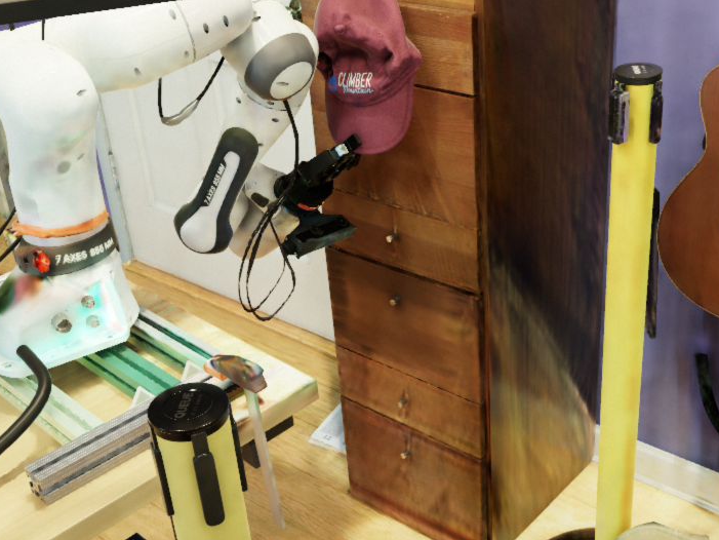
**Question:** Along the viewing direction, how far away is the drawer at [435, 476]? (in m) Answer in JSON.
**Answer:** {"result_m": 2.02}

**Question:** the yellow stanchion post at [217, 509] vs the surface at [344, 122], which is further away
Answer in JSON.
**Answer:** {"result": "surface at [344, 122]"}

**Question:** what is distance between the drawer at [435, 476] and the yellow stanchion post at [217, 509]
(in m) Answer in JSON.
**Answer:** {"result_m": 1.22}

**Question:** what depth is the maroon hat at [368, 30] at
(in m) Answer in JSON.
**Answer:** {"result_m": 1.51}

